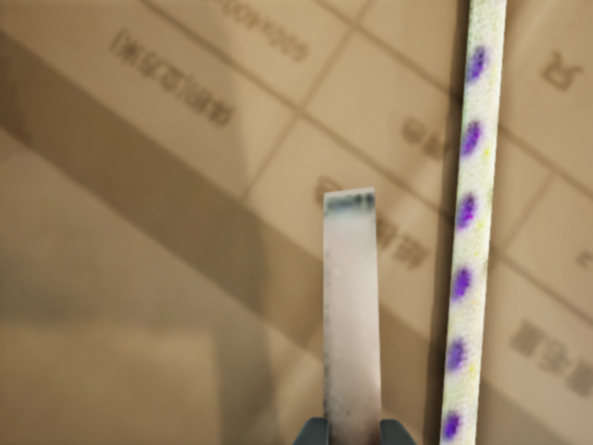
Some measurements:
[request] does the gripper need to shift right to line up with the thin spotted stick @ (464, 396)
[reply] Yep.
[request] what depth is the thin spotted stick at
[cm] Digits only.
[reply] 14.5
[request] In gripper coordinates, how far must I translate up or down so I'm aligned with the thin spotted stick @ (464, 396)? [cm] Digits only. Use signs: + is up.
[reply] -1.2
